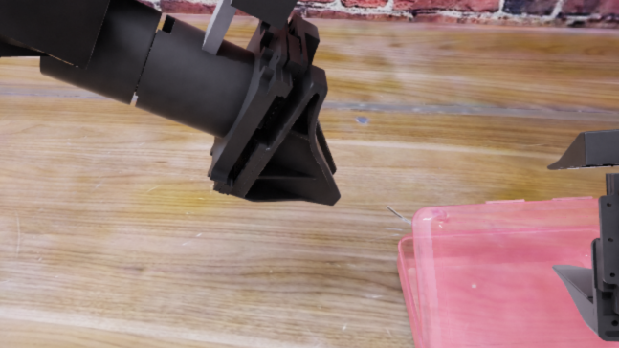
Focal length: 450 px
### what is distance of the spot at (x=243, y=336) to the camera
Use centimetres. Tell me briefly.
40.9 cm or so.

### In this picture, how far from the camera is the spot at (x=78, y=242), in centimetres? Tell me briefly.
About 48.2 cm.

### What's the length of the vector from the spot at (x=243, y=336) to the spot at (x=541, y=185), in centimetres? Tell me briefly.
38.4 cm

